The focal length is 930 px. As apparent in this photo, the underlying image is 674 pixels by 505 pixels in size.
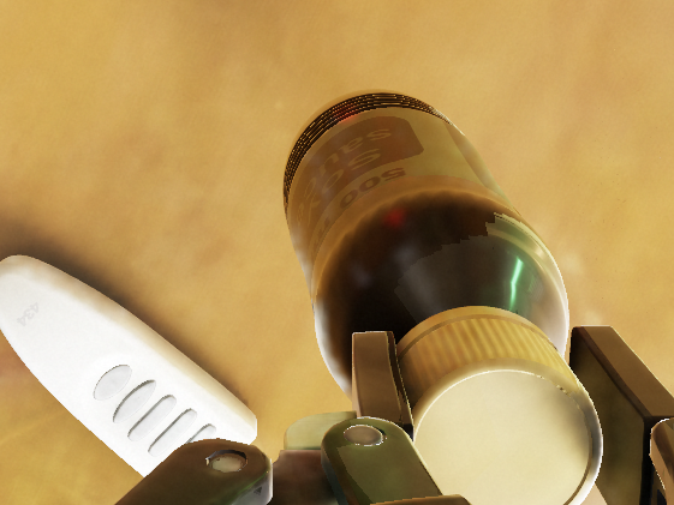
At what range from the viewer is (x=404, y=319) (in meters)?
0.177

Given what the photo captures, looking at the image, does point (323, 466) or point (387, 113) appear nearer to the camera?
point (323, 466)

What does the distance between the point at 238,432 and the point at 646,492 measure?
0.930 feet

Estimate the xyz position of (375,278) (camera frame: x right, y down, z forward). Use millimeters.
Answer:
(8, 5, 185)

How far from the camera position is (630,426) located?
0.140 metres

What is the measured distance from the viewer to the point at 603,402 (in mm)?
152

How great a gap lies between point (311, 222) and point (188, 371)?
6.95 inches

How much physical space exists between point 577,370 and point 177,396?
256 mm

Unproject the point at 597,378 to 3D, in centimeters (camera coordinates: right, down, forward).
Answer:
(4.2, 2.0, 15.5)

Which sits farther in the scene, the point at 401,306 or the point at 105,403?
the point at 105,403

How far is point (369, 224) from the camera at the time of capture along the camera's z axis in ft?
0.645

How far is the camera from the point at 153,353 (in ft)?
1.271

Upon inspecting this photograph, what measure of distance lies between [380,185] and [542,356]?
77mm

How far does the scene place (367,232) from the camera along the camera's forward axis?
19.5 cm

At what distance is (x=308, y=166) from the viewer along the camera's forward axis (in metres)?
0.277

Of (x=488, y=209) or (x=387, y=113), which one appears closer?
(x=488, y=209)

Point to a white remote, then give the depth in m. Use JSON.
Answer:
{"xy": [73, 342], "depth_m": 0.380}

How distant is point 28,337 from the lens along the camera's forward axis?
1.244 feet
